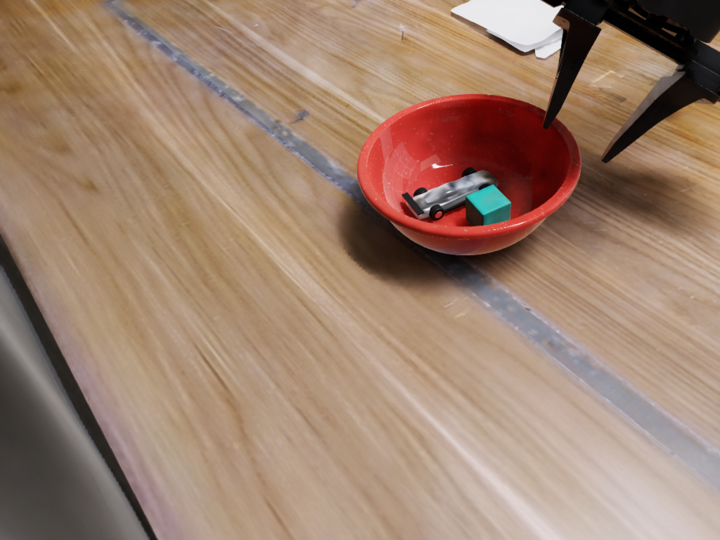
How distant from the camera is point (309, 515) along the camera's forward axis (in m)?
0.37

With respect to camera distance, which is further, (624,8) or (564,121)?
(564,121)

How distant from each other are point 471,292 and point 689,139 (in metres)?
0.25

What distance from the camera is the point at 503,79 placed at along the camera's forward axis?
0.64m

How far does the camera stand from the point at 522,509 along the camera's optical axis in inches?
14.10

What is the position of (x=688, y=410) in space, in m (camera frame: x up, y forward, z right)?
(-0.084, 0.384, 0.196)

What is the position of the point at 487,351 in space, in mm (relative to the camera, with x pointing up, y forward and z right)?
(-54, 430, 85)

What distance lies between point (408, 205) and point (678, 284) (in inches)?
8.08

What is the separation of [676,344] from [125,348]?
0.38m

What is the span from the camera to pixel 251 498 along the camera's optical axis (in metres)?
0.38

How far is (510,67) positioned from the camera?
651 millimetres

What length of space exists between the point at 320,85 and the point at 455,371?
1.236 ft

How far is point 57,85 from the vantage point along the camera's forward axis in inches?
29.41

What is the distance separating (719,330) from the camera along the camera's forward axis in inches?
16.46

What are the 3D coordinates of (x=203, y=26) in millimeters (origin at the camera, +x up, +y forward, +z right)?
(303, 799, -195)

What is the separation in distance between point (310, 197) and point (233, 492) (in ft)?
0.86

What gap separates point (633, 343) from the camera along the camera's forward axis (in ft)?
1.38

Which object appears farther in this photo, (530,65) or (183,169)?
(530,65)

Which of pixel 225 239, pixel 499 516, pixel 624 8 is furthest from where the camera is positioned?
pixel 225 239

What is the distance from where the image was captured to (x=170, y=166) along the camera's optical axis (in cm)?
61.3

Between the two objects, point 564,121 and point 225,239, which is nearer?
point 225,239

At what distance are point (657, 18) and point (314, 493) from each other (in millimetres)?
372

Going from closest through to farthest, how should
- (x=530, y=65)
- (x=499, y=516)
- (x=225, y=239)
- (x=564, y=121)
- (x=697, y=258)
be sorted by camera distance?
(x=499, y=516), (x=697, y=258), (x=225, y=239), (x=564, y=121), (x=530, y=65)
